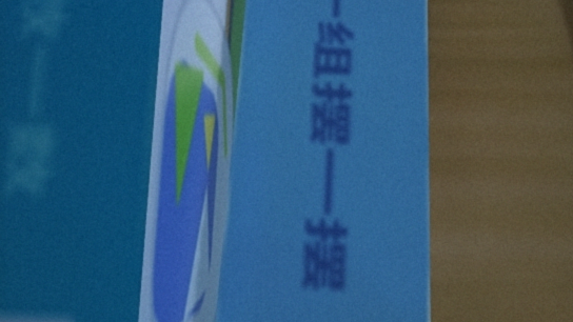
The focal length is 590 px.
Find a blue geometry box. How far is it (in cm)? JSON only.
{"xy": [291, 277], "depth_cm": 7.1}
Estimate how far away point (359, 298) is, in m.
0.07
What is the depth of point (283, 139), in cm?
7.6
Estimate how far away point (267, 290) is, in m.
0.07
